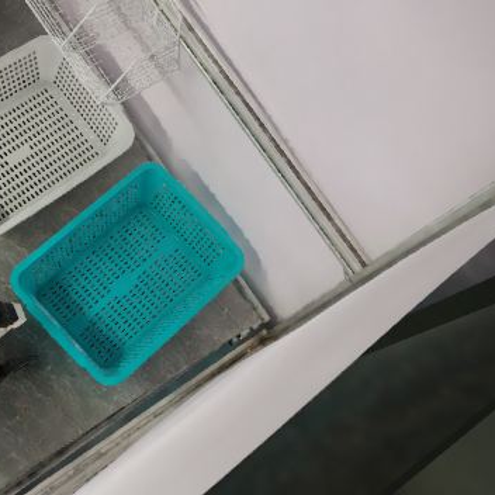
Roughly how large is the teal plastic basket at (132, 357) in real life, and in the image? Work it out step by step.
Physical size: about 35.9 cm
Edges: (53, 338), (200, 204)
Size in the image = sqrt((200 - 53)^2 + (338 - 204)^2) = 199 px
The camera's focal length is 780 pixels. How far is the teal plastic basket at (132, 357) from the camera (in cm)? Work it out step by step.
Distance from the camera = focal length * physical size / size in the image = 780 * 35.9 / 199 = 140.7 cm
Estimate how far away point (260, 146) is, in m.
1.154
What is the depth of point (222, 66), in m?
1.147
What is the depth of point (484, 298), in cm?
247.5
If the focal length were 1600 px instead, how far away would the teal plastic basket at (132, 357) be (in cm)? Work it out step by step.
Distance from the camera = focal length * physical size / size in the image = 1600 * 35.9 / 199 = 288.6 cm
